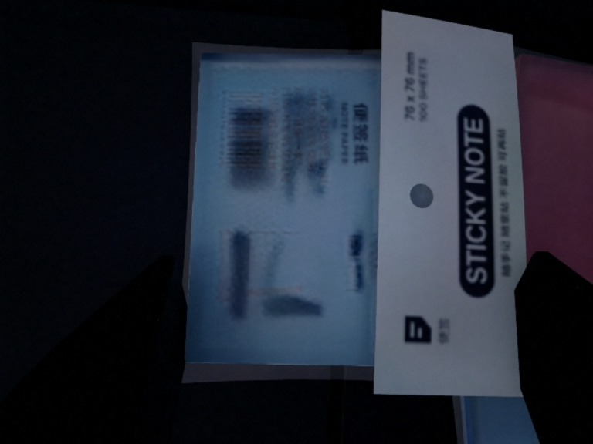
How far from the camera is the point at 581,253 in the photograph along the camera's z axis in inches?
7.57

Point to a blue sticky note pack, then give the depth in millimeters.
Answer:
(354, 280), 121 millimeters

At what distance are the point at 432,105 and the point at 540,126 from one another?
0.328 feet

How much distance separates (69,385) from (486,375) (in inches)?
3.43

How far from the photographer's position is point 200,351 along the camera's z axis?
0.119m

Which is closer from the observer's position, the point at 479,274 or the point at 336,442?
the point at 479,274

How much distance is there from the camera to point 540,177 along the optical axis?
19.6 cm

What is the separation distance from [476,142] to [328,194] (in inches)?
1.47

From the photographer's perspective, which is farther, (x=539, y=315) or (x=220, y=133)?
(x=220, y=133)

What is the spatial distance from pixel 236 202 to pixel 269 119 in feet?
0.074

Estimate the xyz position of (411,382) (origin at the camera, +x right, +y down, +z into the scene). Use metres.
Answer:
(0.025, 0.035, 0.112)

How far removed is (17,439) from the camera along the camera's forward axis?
0.270 ft

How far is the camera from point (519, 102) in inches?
7.92

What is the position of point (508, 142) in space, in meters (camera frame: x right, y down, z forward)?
(0.051, -0.019, 0.125)

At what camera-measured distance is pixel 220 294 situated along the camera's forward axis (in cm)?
12.1

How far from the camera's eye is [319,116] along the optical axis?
0.421ft

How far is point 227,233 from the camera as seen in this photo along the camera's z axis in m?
0.123

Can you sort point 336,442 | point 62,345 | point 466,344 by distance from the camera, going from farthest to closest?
1. point 336,442
2. point 466,344
3. point 62,345
